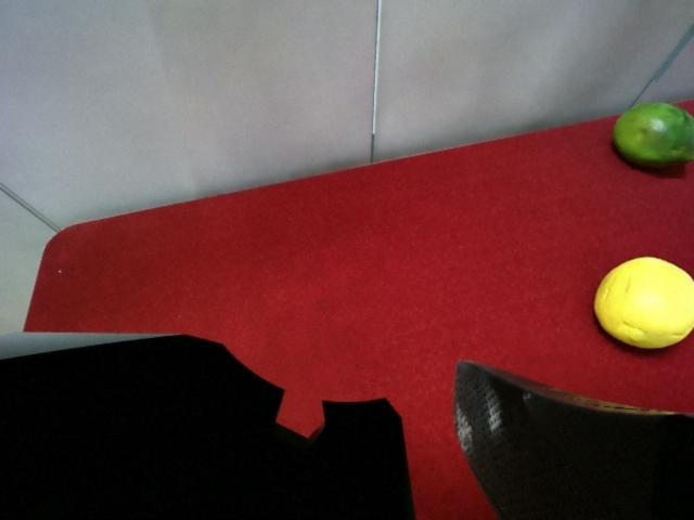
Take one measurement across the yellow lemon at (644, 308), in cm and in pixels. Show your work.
True size ≈ 7.2 cm
Opposite edges: (644, 258), (644, 347)
Size in pixels = 347 - 258 = 89 px
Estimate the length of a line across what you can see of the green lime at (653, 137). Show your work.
True size ≈ 6.9 cm
Opposite edges: (653, 103), (653, 166)
Size in pixels = 166 - 103 = 63 px
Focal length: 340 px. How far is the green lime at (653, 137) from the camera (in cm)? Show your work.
Distance = focal length * true size / size in pixels = 340 * 6.9 / 63 = 37.2 cm
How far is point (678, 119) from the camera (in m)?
0.354
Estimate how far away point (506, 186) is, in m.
0.393
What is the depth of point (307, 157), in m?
0.415
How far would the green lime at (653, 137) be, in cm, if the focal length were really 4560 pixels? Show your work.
Distance = focal length * true size / size in pixels = 4560 * 6.9 / 63 = 499.4 cm
